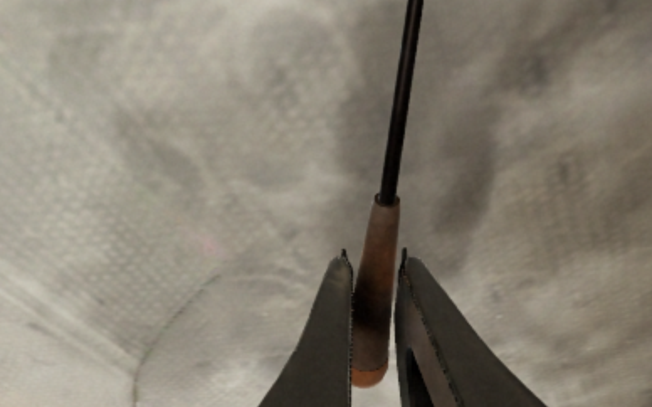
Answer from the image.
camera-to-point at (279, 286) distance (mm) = 159
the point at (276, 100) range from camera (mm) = 115
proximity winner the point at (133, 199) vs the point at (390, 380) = point at (133, 199)
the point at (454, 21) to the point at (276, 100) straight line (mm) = 49
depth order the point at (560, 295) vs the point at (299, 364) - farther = point at (560, 295)
